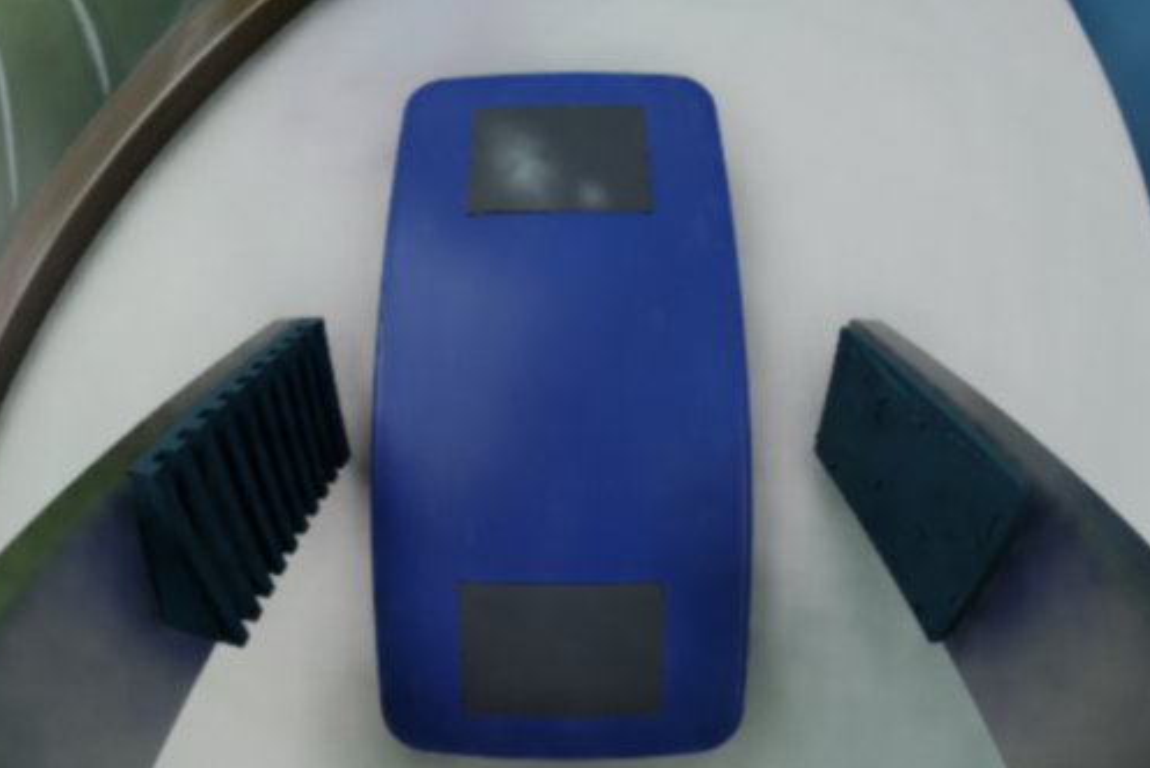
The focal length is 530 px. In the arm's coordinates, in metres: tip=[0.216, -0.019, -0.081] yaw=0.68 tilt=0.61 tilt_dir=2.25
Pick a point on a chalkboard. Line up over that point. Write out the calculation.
Chalkboard: pixel (54, 70)
Spot straight below the gripper: (579, 395)
Gap right in the image ~ -0.192 m
Gap up in the image ~ 0.118 m
Image right, in the arm's axes = (cos(yaw), sin(yaw)) = (cos(0.68), sin(0.68)) = (0.778, 0.629)
Image up, in the arm's axes = (-sin(yaw), cos(yaw)) = (-0.629, 0.778)
Move = gap right * image right + gap up * image up = -0.192 * (0.778, 0.629) + 0.118 * (-0.629, 0.778) = (-0.224, -0.029) m
New position = tip + move = (0.216, -0.019) + (-0.224, -0.029) = (-0.008, -0.048) m
Distance to move = sqrt((-0.224)**2 + (-0.029)**2) = 0.226 m
Already lined up (within 0.02 m)? 0.226 >= 0.02, so no
